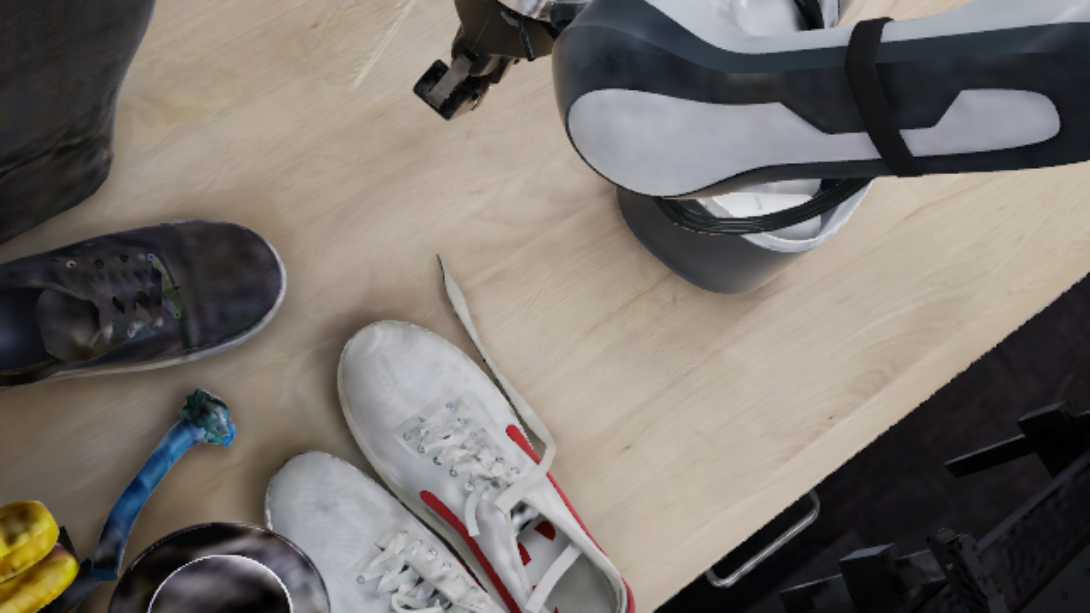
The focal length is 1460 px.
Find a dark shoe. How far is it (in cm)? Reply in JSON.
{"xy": [50, 334], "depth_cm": 77.3}
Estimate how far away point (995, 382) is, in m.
2.020
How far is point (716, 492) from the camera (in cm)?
92.6
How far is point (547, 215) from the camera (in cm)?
95.1
